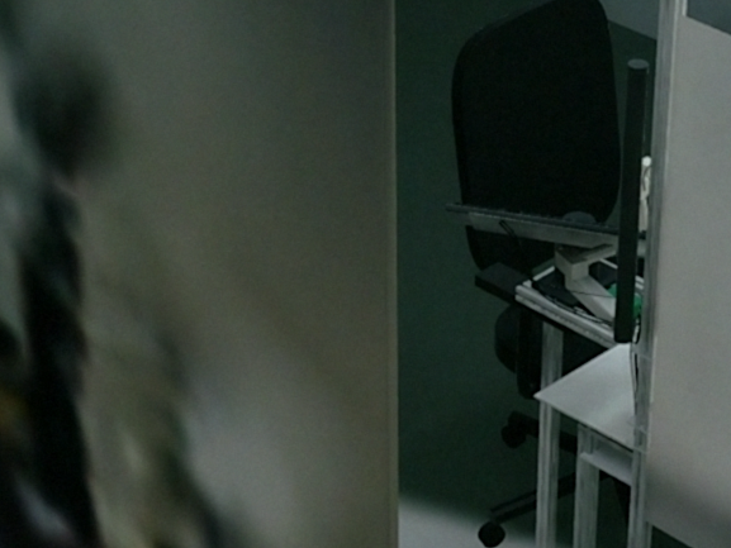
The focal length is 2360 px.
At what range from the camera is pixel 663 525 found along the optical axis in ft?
13.546

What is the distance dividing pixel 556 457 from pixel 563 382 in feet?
2.066

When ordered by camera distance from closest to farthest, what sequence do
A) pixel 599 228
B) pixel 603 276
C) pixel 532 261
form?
1. pixel 599 228
2. pixel 603 276
3. pixel 532 261

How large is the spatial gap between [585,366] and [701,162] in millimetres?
717

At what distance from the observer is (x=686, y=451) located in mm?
4006

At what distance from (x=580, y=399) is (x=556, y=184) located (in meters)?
0.838

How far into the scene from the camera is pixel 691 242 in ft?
12.457

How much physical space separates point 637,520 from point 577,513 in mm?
188

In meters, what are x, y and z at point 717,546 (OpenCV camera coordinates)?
(0.605, 0.468, 4.045)

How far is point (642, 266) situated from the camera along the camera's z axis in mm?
5141

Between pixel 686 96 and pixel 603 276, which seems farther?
pixel 603 276

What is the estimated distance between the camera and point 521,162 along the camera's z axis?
4.870m

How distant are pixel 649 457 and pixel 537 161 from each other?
99.8 centimetres

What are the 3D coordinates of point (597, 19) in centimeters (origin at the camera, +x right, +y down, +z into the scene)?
(48.5, -53.2, 492.7)

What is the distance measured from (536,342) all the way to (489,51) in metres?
0.624

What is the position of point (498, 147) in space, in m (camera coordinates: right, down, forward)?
(0.271, -0.258, 4.810)

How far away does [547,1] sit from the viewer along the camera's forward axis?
4810mm

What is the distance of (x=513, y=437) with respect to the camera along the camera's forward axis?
5.367 meters

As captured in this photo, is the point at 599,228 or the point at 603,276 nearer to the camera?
the point at 599,228

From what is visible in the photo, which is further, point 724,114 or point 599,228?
point 599,228

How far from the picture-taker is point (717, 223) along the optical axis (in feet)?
12.252

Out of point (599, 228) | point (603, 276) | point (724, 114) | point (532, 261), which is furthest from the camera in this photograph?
point (532, 261)

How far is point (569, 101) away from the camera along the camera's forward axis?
16.173 ft
